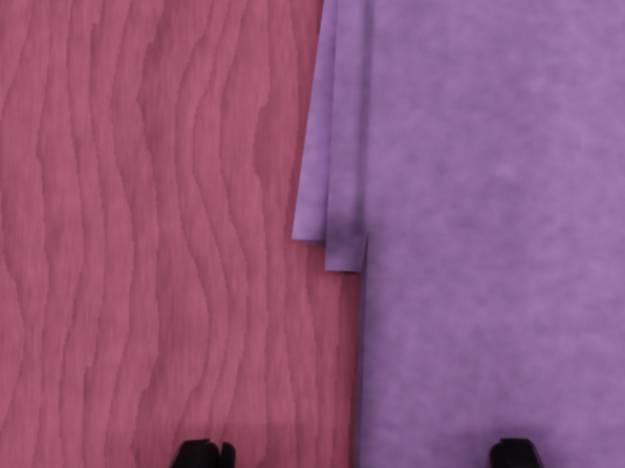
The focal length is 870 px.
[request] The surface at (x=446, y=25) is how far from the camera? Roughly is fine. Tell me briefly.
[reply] About 15cm from the camera.
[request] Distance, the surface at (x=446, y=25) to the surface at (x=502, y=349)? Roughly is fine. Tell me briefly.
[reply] About 6cm.
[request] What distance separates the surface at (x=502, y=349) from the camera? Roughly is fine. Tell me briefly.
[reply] That's 14cm.
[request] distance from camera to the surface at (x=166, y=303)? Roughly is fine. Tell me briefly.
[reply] Estimated at 16cm.
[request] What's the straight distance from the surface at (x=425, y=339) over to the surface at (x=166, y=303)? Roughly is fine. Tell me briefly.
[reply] That's roughly 5cm.
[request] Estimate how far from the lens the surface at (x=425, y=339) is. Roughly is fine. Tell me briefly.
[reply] Roughly 15cm.
